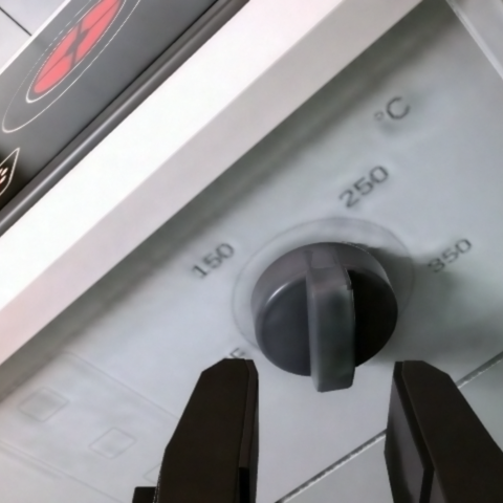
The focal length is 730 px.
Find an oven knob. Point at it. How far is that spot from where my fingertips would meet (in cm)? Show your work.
Where the fingertips would meet: at (321, 396), depth ≈ 16.8 cm
Oven knob: at (300, 307), depth ≈ 19.1 cm
Forward = object depth − fingertip depth = 19.1 − 16.8 = 2.3 cm
Right of the fingertips ≈ -0.4 cm
Down from the fingertips ≈ -1.9 cm
Total distance = √(forward² + right² + down²) = √(2.3² + (-0.4)² + (-1.9)²) = 3.0 cm
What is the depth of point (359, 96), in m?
0.173
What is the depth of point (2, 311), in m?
0.184
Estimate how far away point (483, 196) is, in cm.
19.5
